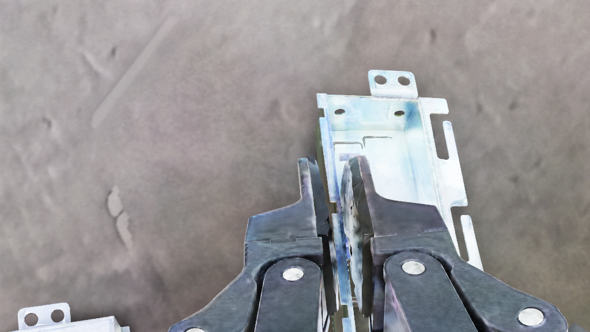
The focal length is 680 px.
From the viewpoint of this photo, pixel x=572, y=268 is 7.9 in away.
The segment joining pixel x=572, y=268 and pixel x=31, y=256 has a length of 6.0 in.
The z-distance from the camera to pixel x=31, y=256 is 7.1 in.
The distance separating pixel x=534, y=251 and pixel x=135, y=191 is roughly 4.6 in.
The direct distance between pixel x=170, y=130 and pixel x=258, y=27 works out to 1.8 in.
